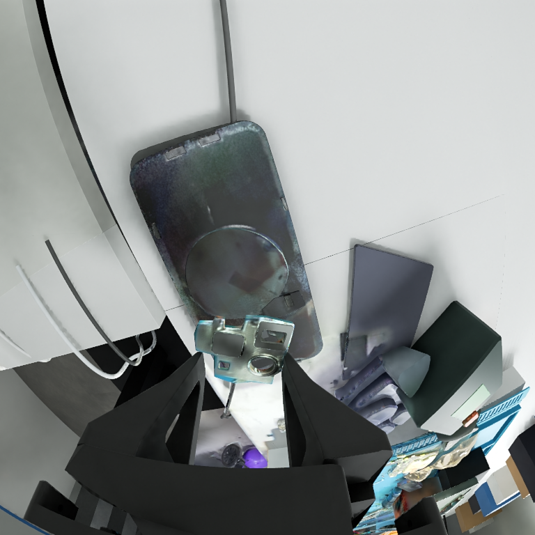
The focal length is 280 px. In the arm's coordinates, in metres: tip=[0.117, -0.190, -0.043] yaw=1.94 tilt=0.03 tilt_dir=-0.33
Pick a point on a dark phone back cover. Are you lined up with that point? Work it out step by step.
Dark phone back cover: pixel (215, 177)
Where the gripper would land: (246, 316)
Gap right in the image ≈ -0.015 m
Gap up in the image ≈ 0.084 m
Image right, in the arm's axes = (cos(yaw), sin(yaw)) = (cos(1.94), sin(1.94)) = (-0.361, 0.933)
Image up, in the arm's axes = (-sin(yaw), cos(yaw)) = (-0.933, -0.361)
Move = gap right × image right + gap up × image up = -0.015 × (-0.361, 0.933) + 0.084 × (-0.933, -0.361) = (-0.073, -0.044) m
New position = tip + move = (0.117, -0.190) + (-0.073, -0.044) = (0.044, -0.234) m
Distance to move = √((-0.073)² + (-0.044)²) = 0.085 m
Lined up (within 0.02 m)? 0.085 ≥ 0.02, so no
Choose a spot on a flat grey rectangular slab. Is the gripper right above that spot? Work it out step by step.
Flat grey rectangular slab: pixel (389, 307)
Where the gripper would land: (246, 316)
Gap right in the image ≈ 0.097 m
Gap up in the image ≈ 0.002 m
Image right, in the arm's axes = (cos(yaw), sin(yaw)) = (cos(1.94), sin(1.94)) = (-0.361, 0.933)
Image up, in the arm's axes = (-sin(yaw), cos(yaw)) = (-0.933, -0.361)
Move = gap right × image right + gap up × image up = 0.097 × (-0.361, 0.933) + 0.002 × (-0.933, -0.361) = (-0.037, 0.090) m
New position = tip + move = (0.117, -0.190) + (-0.037, 0.090) = (0.080, -0.100) m
Distance to move = √((-0.037)² + 0.090²) = 0.097 m
Lined up (within 0.02 m)? 0.097 ≥ 0.02, so no
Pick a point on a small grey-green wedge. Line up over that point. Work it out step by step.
Small grey-green wedge: pixel (410, 378)
Where the gripper would land: (246, 316)
Gap right in the image ≈ 0.115 m
Gap up in the image ≈ -0.038 m
Image right, in the arm's axes = (cos(yaw), sin(yaw)) = (cos(1.94), sin(1.94)) = (-0.361, 0.933)
Image up, in the arm's axes = (-sin(yaw), cos(yaw)) = (-0.933, -0.361)
Move = gap right × image right + gap up × image up = 0.115 × (-0.361, 0.933) + (-0.038) × (-0.933, -0.361) = (-0.006, 0.121) m
New position = tip + move = (0.117, -0.190) + (-0.006, 0.121) = (0.111, -0.069) m
Distance to move = √((-0.006)² + 0.121²) = 0.121 m
Already lined up (within 0.02 m)? 0.121 ≥ 0.02, so no
